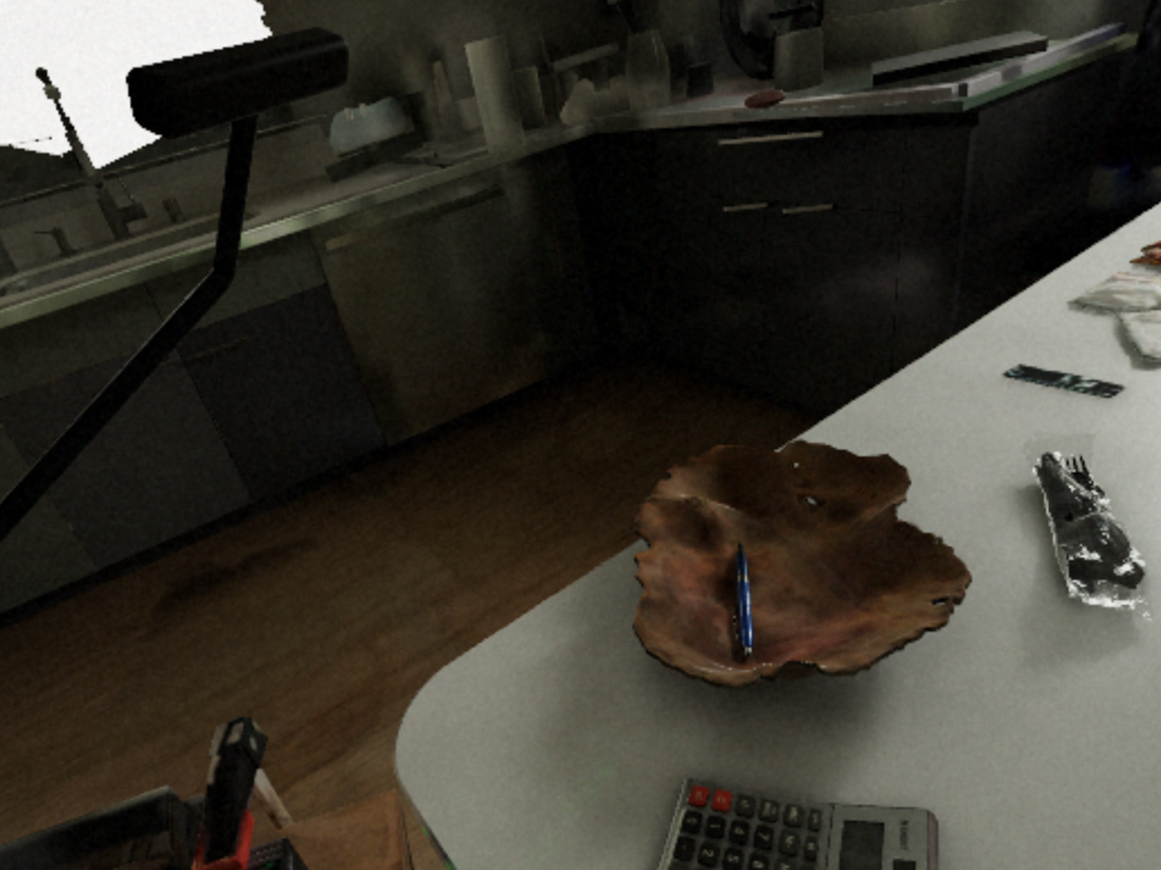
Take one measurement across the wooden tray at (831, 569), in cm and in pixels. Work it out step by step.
Real size ≈ 23.3 cm
Edges: (636, 575), (953, 549)
Size in pixels = √((953 − 636)² + (575 − 549)²) = 318 px
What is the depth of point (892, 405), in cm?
82.6
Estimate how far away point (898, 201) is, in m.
1.632
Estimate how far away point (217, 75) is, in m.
0.443
